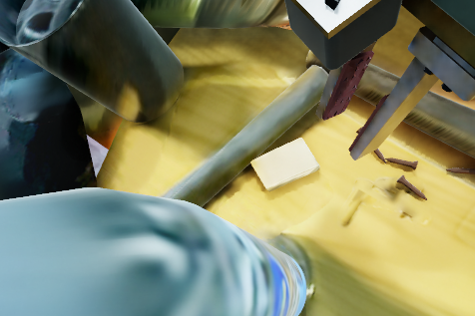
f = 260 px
Tell me if the small pale block is wider than 2.2 inches. (Y/N)

N

Camera-to-small pale block range? No need to be exact.

9 inches

Could you tell me how long the small pale block is in the real world? No need to be exact.

2 inches

